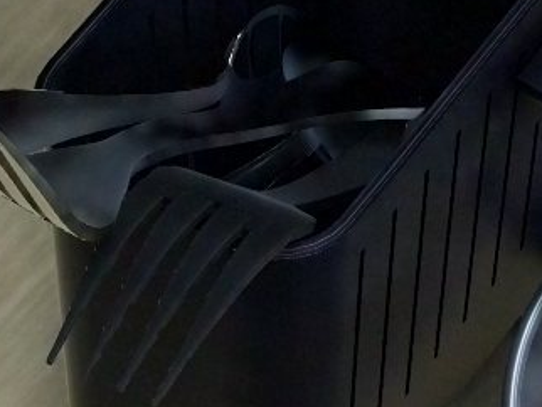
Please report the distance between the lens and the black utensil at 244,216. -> 649 mm
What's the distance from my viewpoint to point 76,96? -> 651 mm
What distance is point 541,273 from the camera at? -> 776 mm
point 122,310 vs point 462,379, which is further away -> point 462,379
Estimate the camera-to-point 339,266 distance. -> 664 mm
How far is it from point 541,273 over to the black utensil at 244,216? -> 139 mm
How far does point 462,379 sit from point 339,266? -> 105 mm
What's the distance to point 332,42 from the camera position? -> 761 mm
